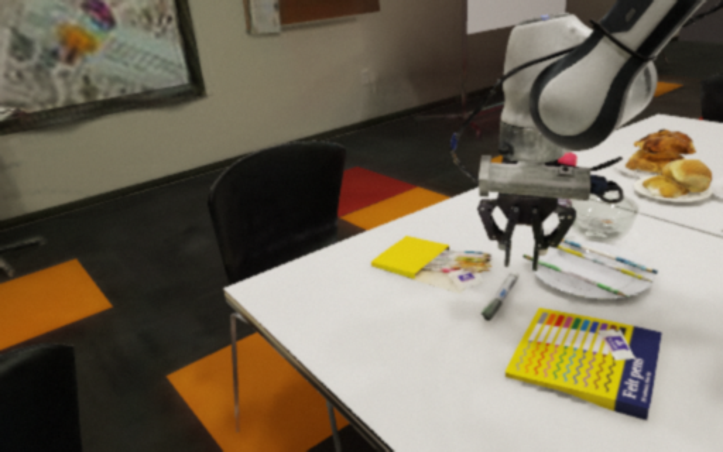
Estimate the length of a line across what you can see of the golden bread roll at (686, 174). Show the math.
Real size ≈ 6.1 cm
Edge pixels: (686, 159), (686, 188)
Size in pixels = 188 - 159 = 29 px
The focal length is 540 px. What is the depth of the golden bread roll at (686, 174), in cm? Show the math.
Distance = focal length * real size / size in pixels = 540 * 6.1 / 29 = 113.6 cm
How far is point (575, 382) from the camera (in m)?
0.664
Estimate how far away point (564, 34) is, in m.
0.647
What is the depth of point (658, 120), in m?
1.670
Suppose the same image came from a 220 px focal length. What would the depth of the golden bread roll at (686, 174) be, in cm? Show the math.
Distance = focal length * real size / size in pixels = 220 * 6.1 / 29 = 46.3 cm
